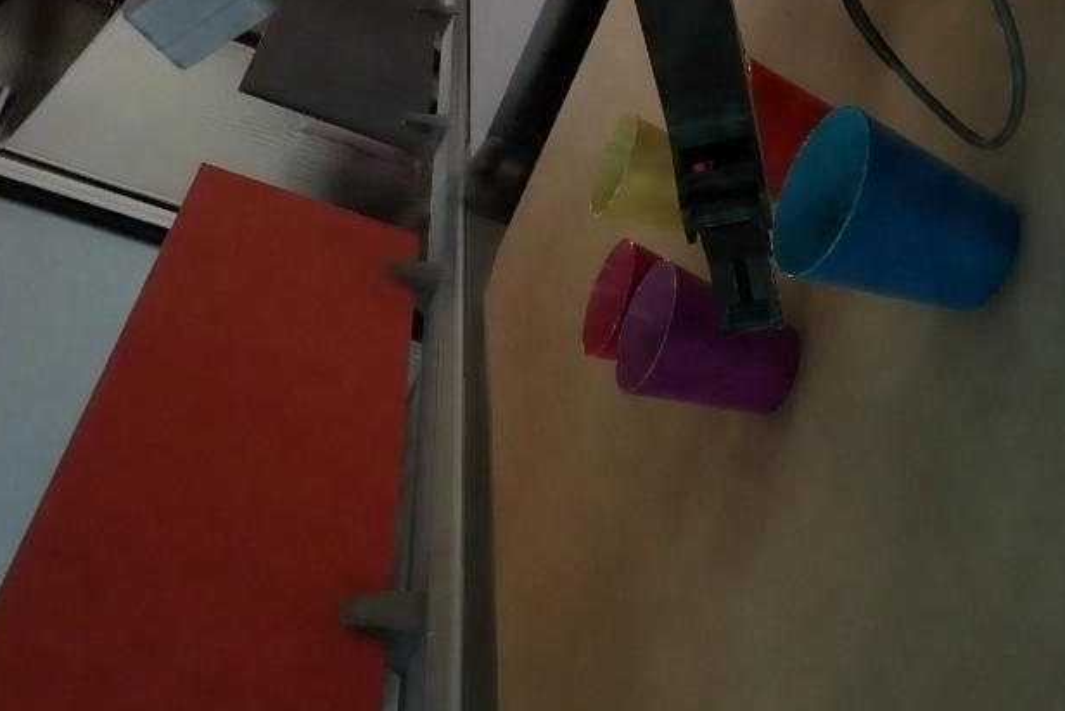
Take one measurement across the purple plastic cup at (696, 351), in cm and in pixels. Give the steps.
True size ≈ 10.1 cm
Opposite edges: (626, 316), (786, 396)
Apparent size = √((786 - 626)² + (396 - 316)²) = 179 px
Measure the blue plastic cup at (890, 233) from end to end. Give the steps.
True size ≈ 10.1 cm
Opposite edges: (788, 172), (994, 295)
Apparent size = √((994 - 788)² + (295 - 172)²) = 240 px
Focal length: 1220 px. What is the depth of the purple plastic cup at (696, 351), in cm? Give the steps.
Distance = focal length × true size / apparent size = 1220 × 10.1 / 179 = 68.8 cm
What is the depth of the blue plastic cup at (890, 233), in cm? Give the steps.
Distance = focal length × true size / apparent size = 1220 × 10.1 / 240 = 51.3 cm
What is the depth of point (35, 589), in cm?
92.2
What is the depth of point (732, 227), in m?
0.347
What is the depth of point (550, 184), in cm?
137.8
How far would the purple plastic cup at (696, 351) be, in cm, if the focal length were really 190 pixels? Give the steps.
Distance = focal length × true size / apparent size = 190 × 10.1 / 179 = 10.7 cm
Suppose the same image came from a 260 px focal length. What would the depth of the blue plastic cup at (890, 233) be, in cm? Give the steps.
Distance = focal length × true size / apparent size = 260 × 10.1 / 240 = 10.9 cm
